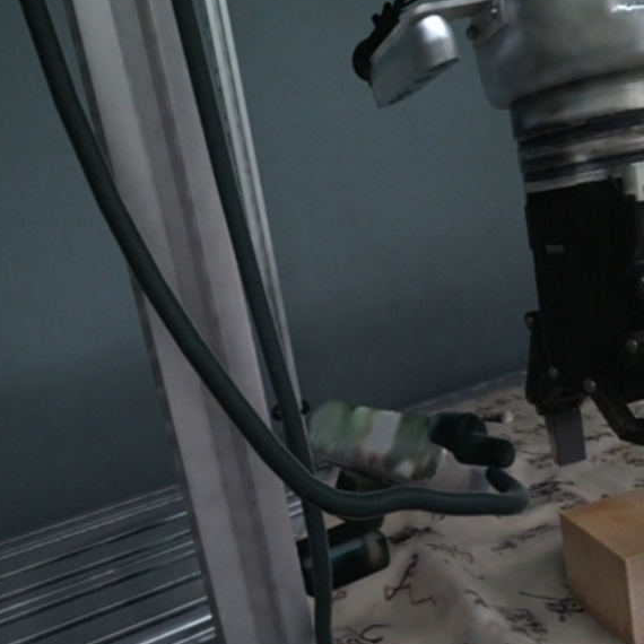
Q: i need the depth for the surface at [241, 272]
Report lengths in meters.
A: 0.169 meters from the camera.
Q: How far would I have to move to get from the surface at [534, 351] to the surface at [177, 206] in a straight line? Report lengths in meters.
A: Just about 0.271 meters.
Q: what is distance between the surface at [46, 181] and the surface at [130, 423]
Report lengths in meters.
A: Around 0.285 meters, point to point.
Q: Quick one: the surface at [534, 351] nearer the lens than the surface at [336, 290]? (Y/N)
A: Y
Q: What's the camera depth reading for the surface at [46, 181]? Report lengths in meters.
A: 0.644 meters from the camera.
Q: Depth comparison between the surface at [130, 423] and the surface at [462, 283]: which is farther?
A: Probably the surface at [462, 283].
